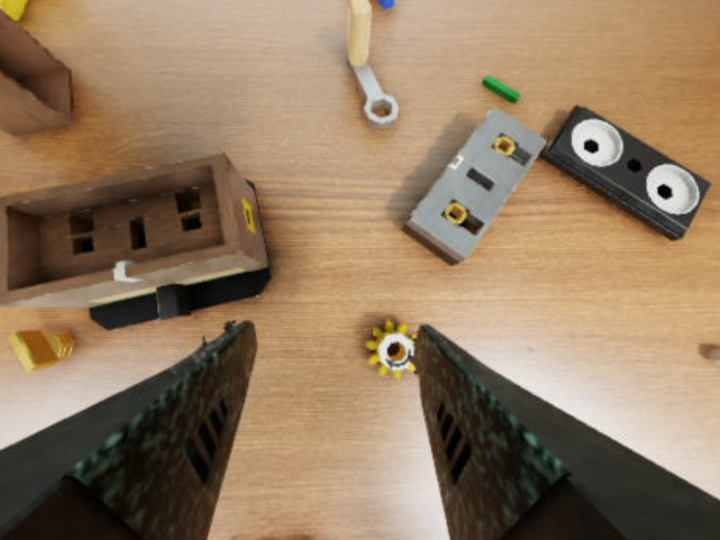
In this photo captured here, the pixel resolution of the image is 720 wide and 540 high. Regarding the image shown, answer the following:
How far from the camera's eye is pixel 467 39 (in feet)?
0.795

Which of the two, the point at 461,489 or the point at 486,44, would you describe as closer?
the point at 461,489

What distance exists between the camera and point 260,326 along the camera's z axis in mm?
189

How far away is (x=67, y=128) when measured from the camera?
20.6 cm

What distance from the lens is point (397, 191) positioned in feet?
0.700

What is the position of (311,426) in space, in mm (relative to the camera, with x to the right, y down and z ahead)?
(-36, 114, 180)

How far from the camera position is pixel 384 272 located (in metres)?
0.202

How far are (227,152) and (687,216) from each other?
0.375m

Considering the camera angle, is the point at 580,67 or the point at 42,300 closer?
the point at 42,300

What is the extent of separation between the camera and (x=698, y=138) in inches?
9.38

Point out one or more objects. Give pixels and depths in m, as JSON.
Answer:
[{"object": "grey rectangular block", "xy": [459, 184], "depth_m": 0.187}, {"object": "crank", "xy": [358, 42], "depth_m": 0.200}, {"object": "black rectangular tray", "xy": [605, 174], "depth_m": 0.208}, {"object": "drawer", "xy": [178, 303], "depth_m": 0.169}, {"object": "gear", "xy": [406, 351], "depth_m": 0.169}, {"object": "yellow knob", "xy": [52, 348], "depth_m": 0.167}]

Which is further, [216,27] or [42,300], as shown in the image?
[216,27]

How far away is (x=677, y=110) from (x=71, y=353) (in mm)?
548

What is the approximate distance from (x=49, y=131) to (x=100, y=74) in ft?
0.221

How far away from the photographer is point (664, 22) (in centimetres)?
25.8

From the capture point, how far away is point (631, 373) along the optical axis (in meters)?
0.200

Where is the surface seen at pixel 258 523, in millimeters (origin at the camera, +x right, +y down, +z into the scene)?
(-70, 174, 169)

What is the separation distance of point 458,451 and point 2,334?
314 millimetres
